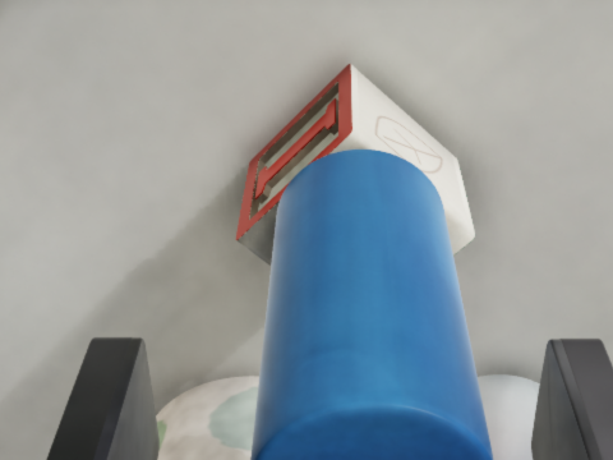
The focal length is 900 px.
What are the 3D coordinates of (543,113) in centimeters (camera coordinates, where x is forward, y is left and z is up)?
(17.5, -4.7, 2.3)

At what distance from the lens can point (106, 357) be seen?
0.373ft

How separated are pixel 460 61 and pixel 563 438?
0.084 metres

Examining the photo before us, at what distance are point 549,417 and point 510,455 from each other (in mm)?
76

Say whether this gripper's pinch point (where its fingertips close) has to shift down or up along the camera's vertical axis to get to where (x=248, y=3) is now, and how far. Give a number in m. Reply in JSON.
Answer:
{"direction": "up", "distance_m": 0.062}

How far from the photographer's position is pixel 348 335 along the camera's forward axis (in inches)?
4.19

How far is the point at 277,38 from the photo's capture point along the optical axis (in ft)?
0.553

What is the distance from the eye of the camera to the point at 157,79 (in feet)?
0.570

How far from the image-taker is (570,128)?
17.7cm

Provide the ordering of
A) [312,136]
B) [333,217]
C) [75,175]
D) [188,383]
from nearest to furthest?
[333,217] → [312,136] → [75,175] → [188,383]

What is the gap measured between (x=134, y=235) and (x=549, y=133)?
0.293 feet

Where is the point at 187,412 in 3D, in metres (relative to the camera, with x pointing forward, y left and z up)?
(0.208, 0.028, -0.042)

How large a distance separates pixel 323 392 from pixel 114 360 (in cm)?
2.9

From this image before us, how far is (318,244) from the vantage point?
0.412ft

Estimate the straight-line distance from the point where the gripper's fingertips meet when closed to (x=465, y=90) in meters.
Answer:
0.071

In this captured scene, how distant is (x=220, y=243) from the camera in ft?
0.636

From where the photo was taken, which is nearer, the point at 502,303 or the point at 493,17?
the point at 493,17

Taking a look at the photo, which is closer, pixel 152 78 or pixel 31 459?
pixel 152 78

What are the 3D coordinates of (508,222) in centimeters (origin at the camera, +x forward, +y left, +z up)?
(18.9, -4.3, 0.1)

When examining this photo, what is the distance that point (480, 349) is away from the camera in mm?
208

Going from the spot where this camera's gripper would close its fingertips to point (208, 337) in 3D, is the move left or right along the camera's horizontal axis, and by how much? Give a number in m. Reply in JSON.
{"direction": "left", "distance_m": 0.028}

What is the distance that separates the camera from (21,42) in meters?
0.171

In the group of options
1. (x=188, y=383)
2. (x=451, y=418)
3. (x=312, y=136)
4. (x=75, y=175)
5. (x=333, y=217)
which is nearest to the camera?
(x=451, y=418)

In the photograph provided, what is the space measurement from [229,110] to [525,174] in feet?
0.202

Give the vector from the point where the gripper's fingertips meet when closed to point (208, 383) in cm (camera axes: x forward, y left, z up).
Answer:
(8.8, 2.9, -1.7)

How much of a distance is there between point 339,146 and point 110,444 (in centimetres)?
6.5

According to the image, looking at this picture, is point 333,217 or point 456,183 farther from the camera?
point 456,183
